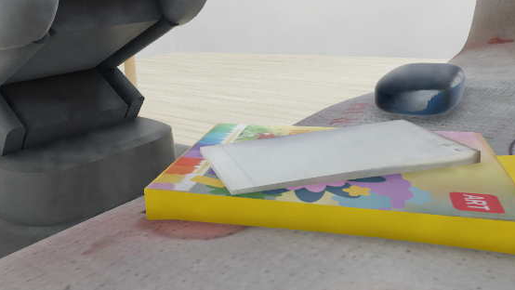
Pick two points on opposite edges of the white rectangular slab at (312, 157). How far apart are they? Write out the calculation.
True size ≈ 13.4 cm
Edge pixels: (213, 170), (453, 139)
Size in the image = √((453 − 213)² + (170 − 139)²) = 242 px
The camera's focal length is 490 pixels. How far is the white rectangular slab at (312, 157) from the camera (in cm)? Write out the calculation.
Depth = focal length × true size ÷ size in the image = 490 × 13.4 ÷ 242 = 27.1 cm
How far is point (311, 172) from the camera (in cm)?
24.6
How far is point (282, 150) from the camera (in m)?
0.281
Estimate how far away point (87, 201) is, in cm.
55.1
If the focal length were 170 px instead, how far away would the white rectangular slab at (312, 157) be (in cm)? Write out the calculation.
Depth = focal length × true size ÷ size in the image = 170 × 13.4 ÷ 242 = 9.4 cm
